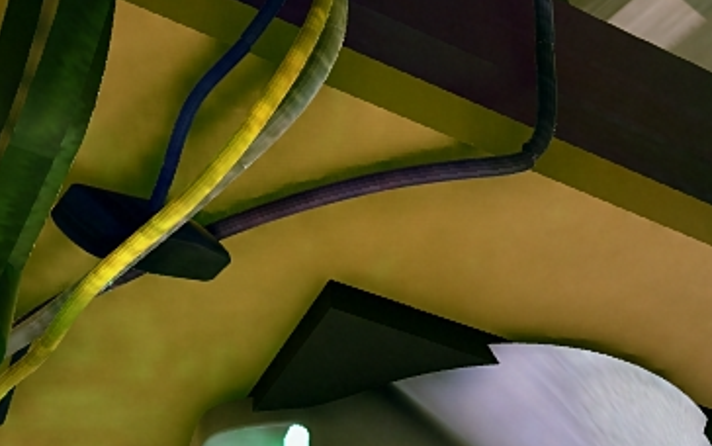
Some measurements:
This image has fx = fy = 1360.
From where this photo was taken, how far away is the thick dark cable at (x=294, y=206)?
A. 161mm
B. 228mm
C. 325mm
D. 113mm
C. 325mm
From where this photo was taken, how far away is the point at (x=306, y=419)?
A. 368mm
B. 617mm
A. 368mm
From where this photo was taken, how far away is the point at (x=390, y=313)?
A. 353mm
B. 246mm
A. 353mm
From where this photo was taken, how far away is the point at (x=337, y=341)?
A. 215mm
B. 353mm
B. 353mm
